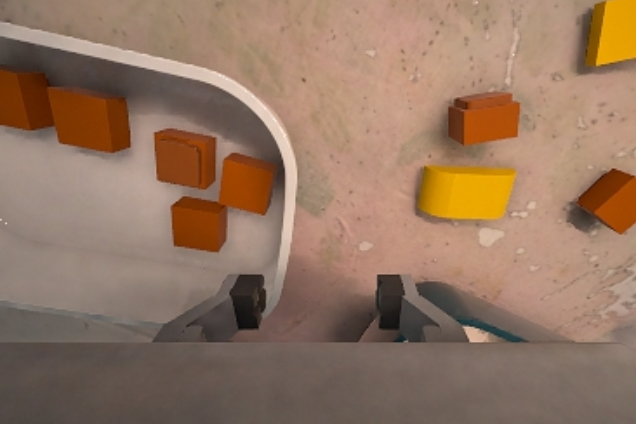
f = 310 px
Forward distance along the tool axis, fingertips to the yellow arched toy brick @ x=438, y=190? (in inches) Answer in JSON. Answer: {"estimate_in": 3.4}
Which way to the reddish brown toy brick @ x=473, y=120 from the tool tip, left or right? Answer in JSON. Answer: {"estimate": "right"}
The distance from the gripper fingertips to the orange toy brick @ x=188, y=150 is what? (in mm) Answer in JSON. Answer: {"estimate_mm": 125}
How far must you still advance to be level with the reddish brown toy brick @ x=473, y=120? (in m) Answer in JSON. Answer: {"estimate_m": 0.077}
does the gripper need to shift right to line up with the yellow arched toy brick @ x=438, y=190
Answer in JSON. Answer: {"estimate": true}
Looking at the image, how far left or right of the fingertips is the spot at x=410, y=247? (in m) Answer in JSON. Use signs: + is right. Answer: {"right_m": 0.065}
